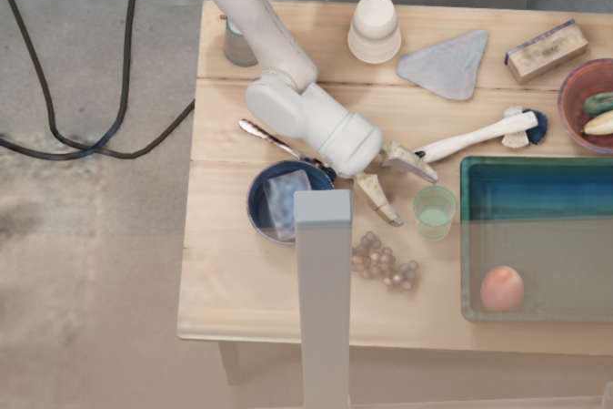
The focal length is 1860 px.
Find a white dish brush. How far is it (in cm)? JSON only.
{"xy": [531, 127], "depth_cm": 298.6}
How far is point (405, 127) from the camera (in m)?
3.019
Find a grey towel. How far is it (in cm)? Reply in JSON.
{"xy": [453, 58], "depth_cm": 305.4}
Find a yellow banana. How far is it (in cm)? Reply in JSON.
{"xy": [598, 126], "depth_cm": 297.0}
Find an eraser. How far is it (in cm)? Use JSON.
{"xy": [552, 44], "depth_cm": 303.1}
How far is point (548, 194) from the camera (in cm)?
297.3
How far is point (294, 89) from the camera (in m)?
2.864
